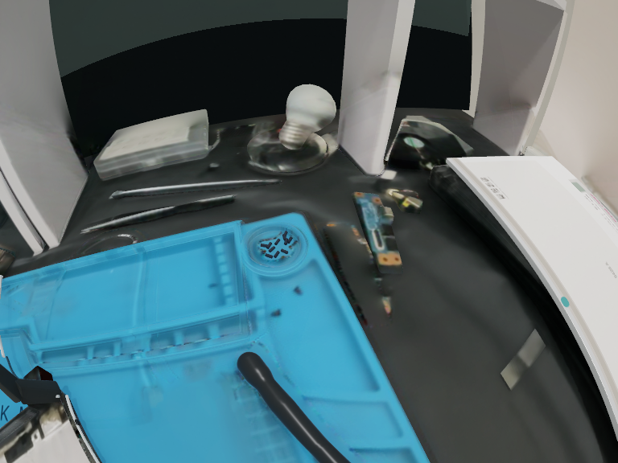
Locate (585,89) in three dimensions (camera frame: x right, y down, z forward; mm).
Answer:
(342, -176, 190)

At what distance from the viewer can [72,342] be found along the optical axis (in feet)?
0.35

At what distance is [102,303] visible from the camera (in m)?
0.13

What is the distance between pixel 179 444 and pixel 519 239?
0.23m

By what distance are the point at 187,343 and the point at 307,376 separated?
62mm

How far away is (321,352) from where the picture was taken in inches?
4.93

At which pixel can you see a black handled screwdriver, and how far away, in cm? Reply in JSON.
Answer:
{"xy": [267, 389], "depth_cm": 10.1}

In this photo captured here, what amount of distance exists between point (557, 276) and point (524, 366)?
0.07 meters

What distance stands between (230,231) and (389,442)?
154mm

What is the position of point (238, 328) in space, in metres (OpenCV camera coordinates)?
(-0.036, 0.049, 0.132)

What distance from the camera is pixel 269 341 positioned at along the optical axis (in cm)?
12.8

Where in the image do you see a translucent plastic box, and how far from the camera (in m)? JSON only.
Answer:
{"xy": [186, 129], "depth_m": 0.261}

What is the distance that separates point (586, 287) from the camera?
4.87 inches

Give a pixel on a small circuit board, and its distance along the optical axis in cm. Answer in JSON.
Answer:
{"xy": [379, 242], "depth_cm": 17.9}

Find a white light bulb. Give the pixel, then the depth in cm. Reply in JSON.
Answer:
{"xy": [306, 104], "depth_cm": 23.8}

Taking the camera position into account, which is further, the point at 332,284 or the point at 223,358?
the point at 332,284

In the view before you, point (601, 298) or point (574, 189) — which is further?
point (574, 189)

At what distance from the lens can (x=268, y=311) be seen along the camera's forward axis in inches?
5.53

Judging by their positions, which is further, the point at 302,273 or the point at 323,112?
the point at 323,112

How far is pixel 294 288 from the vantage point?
0.15m

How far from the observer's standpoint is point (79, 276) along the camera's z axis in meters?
0.14
